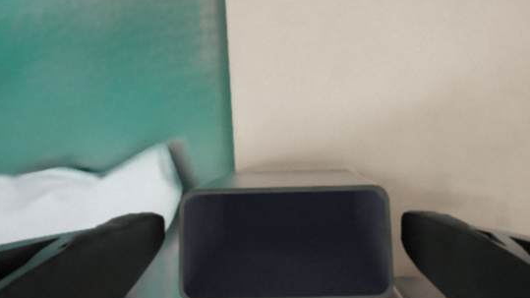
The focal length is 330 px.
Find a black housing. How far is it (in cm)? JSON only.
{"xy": [277, 219], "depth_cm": 13.0}
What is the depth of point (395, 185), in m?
0.134
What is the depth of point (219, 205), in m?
0.123
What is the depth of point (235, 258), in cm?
11.1
